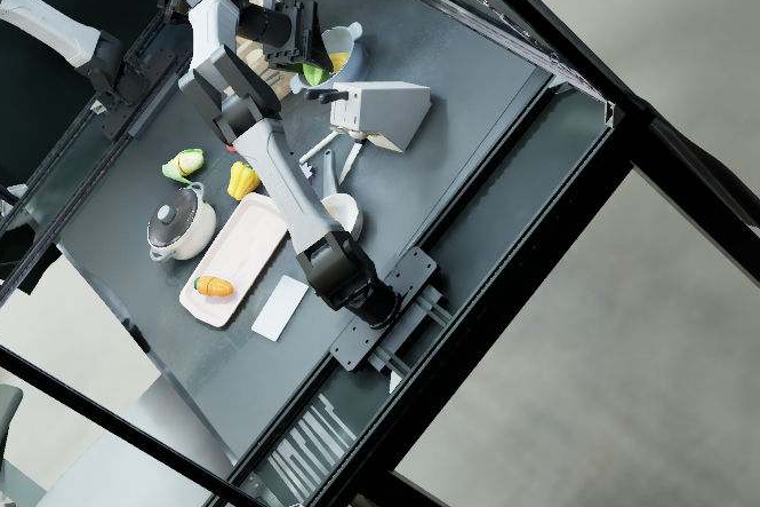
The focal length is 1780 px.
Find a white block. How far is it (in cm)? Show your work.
Location: (408, 105)
Edge pixels: (372, 142), (386, 81)
Apparent span = sqrt((386 - 372)^2 + (142 - 81)^2) = 63 px
Real span: about 9.7 cm
Distance from the camera = focal length * real span / apparent span = 1780 * 9.7 / 63 = 274.1 cm
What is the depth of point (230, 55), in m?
2.54
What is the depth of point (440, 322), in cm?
249.4
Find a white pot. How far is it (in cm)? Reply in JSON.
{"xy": [204, 220], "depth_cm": 295.8}
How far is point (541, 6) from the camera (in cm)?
232.2
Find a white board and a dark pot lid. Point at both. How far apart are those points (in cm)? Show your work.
White board: at (292, 299), depth: about 275.8 cm
Dark pot lid: at (178, 210), depth: about 296.7 cm
Offset across the image: about 23.9 cm
Depth offset = 296.7 - 275.8 = 20.9 cm
Total distance = sqrt(offset across the image^2 + depth offset^2) = sqrt(23.9^2 + 20.9^2) = 31.7 cm
